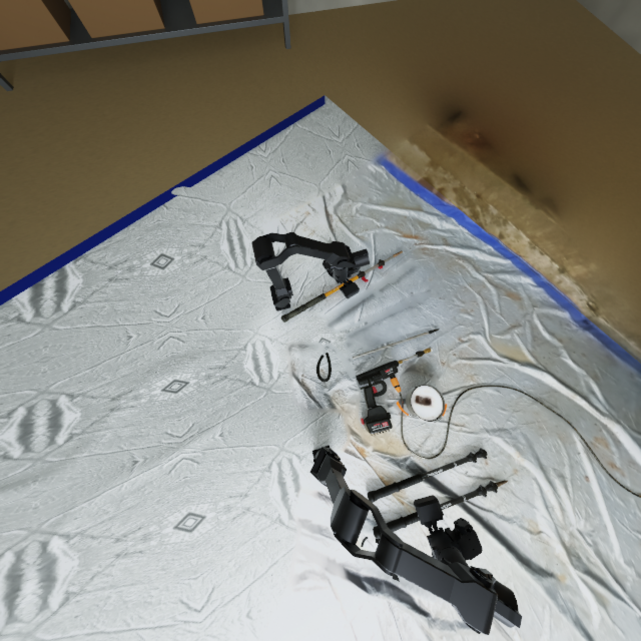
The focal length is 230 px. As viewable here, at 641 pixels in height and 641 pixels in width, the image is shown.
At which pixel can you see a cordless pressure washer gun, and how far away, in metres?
(381, 421), 0.818 metres

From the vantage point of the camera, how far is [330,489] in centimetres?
59.3

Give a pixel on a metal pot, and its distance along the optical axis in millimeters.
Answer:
(434, 414), 840 millimeters

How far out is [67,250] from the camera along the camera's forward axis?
109.0 centimetres

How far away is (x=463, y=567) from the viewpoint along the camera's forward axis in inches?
17.40

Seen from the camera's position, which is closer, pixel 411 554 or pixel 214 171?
pixel 411 554

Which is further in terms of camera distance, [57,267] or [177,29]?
[177,29]

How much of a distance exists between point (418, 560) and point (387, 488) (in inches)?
16.69

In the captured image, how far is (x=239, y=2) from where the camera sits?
55.19 inches

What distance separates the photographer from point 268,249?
63.3cm

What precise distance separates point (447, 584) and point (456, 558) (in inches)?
4.53

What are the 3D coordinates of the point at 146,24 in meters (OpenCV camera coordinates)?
(-1.029, -1.752, 1.378)

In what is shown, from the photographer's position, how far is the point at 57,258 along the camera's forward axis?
42.35 inches

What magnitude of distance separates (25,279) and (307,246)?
4.391ft

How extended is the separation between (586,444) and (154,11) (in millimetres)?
3009

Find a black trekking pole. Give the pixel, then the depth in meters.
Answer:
[492, 487], 0.805 meters

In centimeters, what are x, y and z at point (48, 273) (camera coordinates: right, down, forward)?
(-122.8, -21.0, 105.1)

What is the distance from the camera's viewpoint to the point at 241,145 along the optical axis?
51.91 inches

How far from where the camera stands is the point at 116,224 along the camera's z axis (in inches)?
44.85
